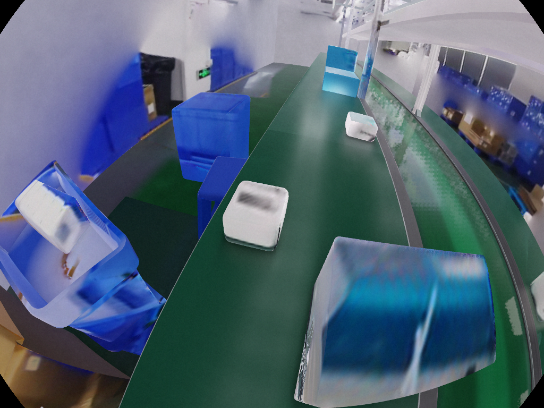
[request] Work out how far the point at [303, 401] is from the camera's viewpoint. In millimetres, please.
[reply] 141 mm
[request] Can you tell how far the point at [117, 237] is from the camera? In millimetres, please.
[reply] 395 mm
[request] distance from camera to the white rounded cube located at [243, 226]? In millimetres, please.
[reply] 297 mm
